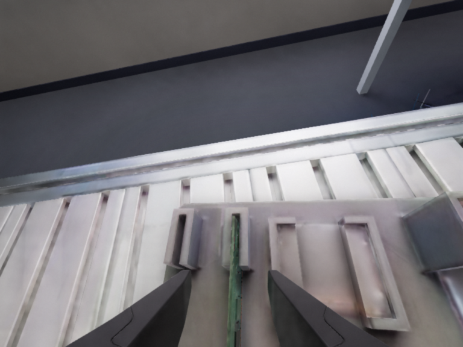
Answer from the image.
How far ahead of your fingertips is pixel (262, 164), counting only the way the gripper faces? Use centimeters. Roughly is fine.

Roughly 9 cm.

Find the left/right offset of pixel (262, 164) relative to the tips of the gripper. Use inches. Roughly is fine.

Right: 1 in.

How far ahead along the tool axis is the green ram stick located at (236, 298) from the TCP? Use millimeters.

Roughly 14 mm.

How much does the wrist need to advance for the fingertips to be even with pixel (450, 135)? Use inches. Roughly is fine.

Roughly 3 in.

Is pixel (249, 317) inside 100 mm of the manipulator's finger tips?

Yep.

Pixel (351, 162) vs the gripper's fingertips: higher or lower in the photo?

Higher.

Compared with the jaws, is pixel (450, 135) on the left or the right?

Right.

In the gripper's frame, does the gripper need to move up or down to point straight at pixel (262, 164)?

Up.

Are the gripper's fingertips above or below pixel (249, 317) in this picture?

Above.

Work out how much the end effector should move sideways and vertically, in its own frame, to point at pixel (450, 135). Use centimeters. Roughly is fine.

Right: 19 cm, then up: 8 cm.

